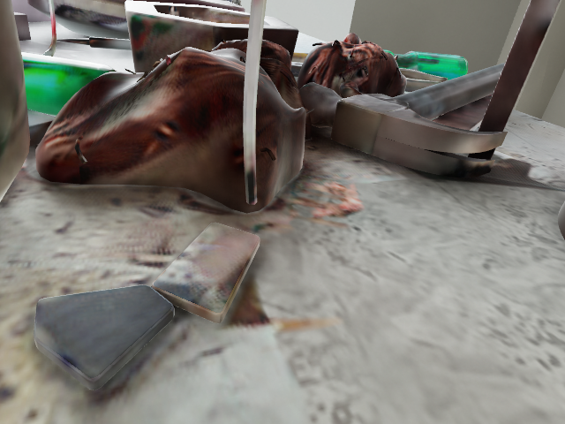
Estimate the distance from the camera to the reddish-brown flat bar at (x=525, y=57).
Approx. 17.0 cm.

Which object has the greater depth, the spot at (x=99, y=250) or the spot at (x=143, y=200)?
The spot at (x=143, y=200).

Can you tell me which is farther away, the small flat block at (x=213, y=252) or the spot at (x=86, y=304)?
The small flat block at (x=213, y=252).

